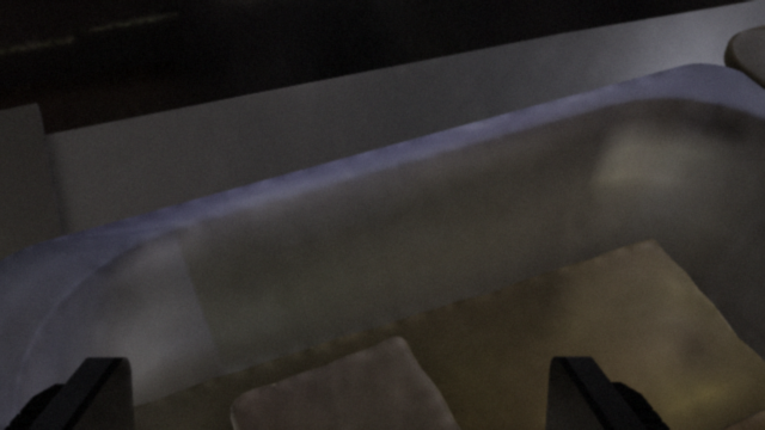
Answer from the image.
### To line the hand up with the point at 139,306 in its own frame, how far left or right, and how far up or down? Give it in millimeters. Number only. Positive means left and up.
(70, -20)

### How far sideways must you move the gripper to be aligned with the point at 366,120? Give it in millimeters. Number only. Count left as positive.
-11

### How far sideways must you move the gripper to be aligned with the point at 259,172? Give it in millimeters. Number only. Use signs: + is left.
46

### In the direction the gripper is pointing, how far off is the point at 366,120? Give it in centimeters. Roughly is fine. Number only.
31

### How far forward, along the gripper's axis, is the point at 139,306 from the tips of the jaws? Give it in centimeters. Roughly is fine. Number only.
11

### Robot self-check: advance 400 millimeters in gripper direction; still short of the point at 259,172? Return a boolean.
false

